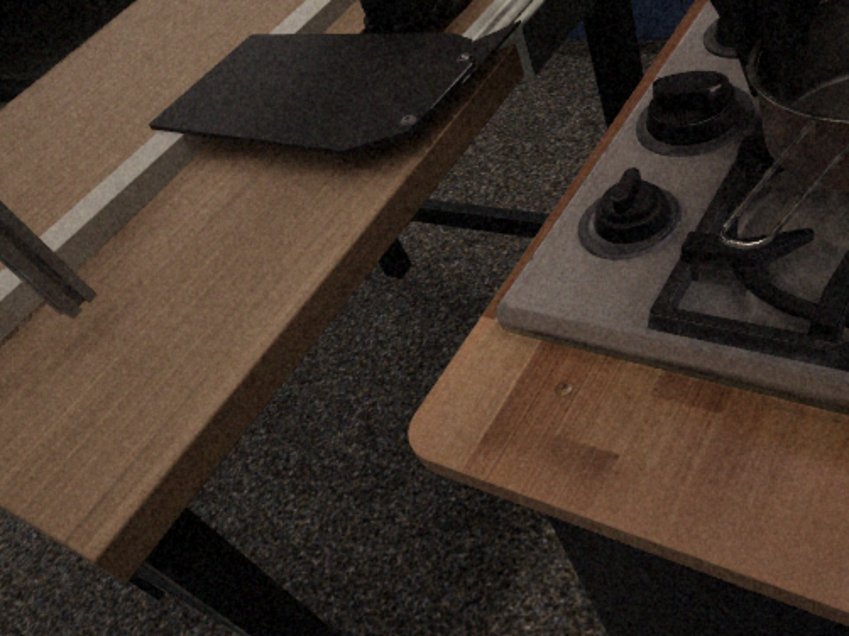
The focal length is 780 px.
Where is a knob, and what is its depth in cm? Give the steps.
Position in the image: (679, 109)
Edge pixels: (648, 108), (740, 108)
Span in pixels = 740 - 648 = 92 px
True span ~ 4.5 cm
Distance = focal length * true span / span in pixels = 780 * 4.5 / 92 = 38.2 cm
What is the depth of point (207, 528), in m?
0.446
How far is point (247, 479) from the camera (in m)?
1.101
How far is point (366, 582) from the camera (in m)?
0.935
